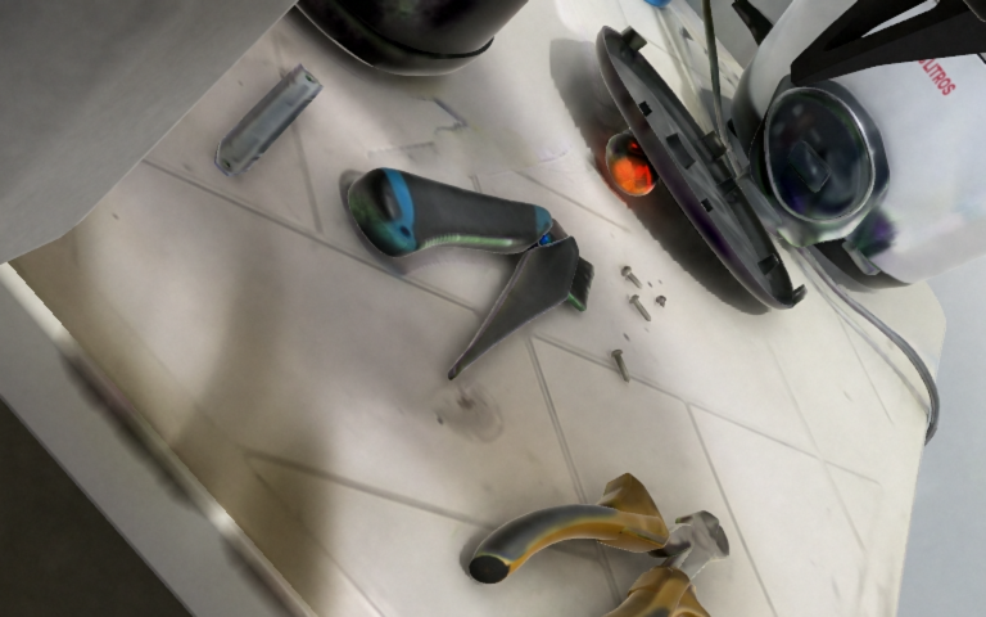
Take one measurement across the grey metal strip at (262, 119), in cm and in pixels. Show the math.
True size ≈ 1.5 cm
Edge pixels: (251, 108), (279, 135)
Apparent size = √((279 − 251)² + (135 − 108)²) = 39 px
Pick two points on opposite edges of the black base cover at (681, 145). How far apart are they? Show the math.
True size ≈ 20.2 cm
Edge pixels: (602, 27), (789, 308)
Apparent size = √((789 − 602)² + (308 − 27)²) = 338 px
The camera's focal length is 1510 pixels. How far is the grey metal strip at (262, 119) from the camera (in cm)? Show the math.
Depth = focal length × true size / apparent size = 1510 × 1.5 / 39 = 58.1 cm
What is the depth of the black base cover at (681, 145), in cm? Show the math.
Depth = focal length × true size / apparent size = 1510 × 20.2 / 338 = 90.2 cm
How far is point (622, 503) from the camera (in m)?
0.587
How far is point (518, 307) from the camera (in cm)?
65.5
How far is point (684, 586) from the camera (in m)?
0.579
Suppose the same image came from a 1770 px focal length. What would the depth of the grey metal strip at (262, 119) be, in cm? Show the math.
Depth = focal length × true size / apparent size = 1770 × 1.5 / 39 = 68.1 cm
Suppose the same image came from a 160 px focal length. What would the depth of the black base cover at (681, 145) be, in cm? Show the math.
Depth = focal length × true size / apparent size = 160 × 20.2 / 338 = 9.6 cm
